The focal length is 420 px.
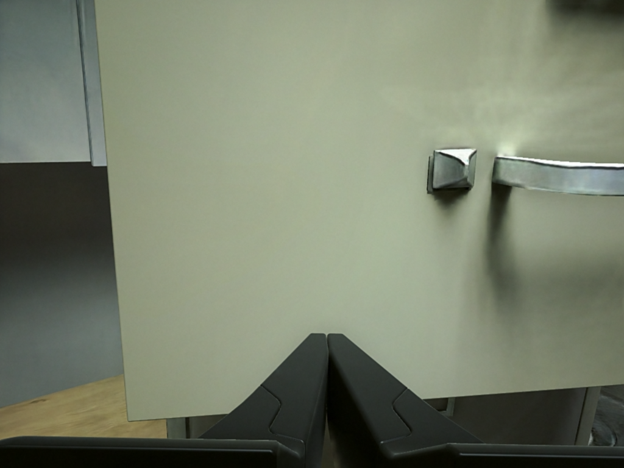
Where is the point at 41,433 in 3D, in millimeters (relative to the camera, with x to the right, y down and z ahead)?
(-482, 356, 755)

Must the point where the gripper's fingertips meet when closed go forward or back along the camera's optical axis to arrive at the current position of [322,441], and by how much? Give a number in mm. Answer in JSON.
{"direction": "back", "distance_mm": 22}

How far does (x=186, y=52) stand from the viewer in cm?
12.3

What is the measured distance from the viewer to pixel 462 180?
0.456 ft

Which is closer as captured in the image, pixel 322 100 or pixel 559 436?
pixel 322 100

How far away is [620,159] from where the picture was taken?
0.155 m

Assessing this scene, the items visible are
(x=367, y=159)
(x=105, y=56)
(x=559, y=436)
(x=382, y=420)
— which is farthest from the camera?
(x=559, y=436)

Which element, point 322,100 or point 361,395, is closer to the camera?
point 361,395

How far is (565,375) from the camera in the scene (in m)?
0.177

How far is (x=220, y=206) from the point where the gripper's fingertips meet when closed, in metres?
0.057

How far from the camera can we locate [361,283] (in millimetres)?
150

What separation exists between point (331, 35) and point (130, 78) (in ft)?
0.199

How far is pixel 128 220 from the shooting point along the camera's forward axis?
13.2 cm

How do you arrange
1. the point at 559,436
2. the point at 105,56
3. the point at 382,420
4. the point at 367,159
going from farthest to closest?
the point at 559,436
the point at 367,159
the point at 105,56
the point at 382,420

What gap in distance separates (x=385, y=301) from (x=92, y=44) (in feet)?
2.920

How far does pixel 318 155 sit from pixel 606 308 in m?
0.134

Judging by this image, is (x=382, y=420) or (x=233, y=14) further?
(x=233, y=14)

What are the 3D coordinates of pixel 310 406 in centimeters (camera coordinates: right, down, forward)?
(0.0, 2.8, 6.8)

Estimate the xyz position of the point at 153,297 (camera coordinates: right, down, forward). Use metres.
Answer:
(-0.052, 0.021, 0.139)

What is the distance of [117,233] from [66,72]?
83.9cm

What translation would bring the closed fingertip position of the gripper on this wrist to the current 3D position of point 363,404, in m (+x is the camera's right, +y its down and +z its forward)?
(0.005, -0.003, -0.042)

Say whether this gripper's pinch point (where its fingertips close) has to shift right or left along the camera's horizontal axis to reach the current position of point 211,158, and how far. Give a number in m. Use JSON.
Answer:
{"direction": "left", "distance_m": 0.034}

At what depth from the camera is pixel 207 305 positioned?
143 millimetres

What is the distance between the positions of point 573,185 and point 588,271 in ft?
0.198

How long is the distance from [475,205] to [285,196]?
0.222 ft

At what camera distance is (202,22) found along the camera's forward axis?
121 millimetres

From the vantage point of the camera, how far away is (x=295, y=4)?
124 mm
